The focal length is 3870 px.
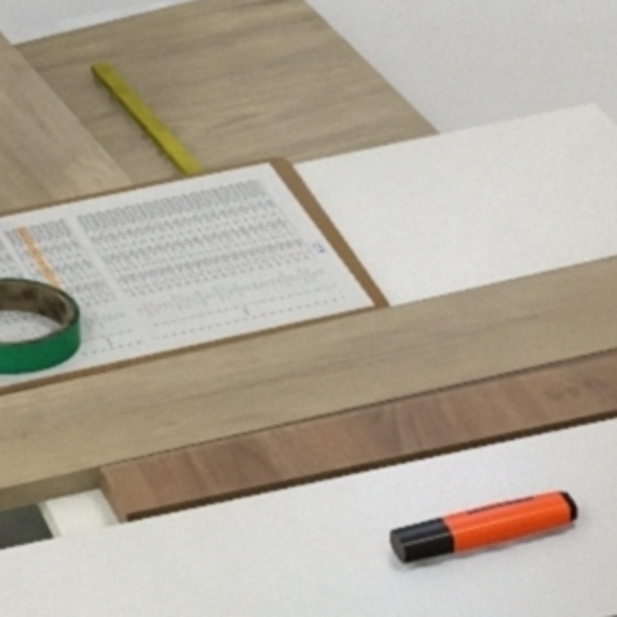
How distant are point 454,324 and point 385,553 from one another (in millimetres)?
261

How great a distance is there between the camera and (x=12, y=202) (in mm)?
2990

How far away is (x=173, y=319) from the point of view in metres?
2.63

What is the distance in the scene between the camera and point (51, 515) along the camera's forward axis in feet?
8.05

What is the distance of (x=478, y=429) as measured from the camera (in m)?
2.49

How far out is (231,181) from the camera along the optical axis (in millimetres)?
2789

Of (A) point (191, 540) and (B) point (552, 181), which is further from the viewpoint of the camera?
(B) point (552, 181)

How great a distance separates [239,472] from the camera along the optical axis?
2456 mm

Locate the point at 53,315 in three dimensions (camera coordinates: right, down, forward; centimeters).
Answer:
(-17.4, 0.5, 263.1)

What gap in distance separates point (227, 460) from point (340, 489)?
0.253 feet

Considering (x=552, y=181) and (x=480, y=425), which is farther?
(x=552, y=181)

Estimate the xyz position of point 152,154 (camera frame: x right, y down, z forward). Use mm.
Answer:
(-125, -123, 3088)

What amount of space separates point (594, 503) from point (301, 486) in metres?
0.18

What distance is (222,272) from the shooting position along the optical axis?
268.4 cm

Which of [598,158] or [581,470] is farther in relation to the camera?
[598,158]

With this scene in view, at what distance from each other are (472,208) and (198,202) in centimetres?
19.5

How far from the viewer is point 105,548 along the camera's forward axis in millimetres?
2394
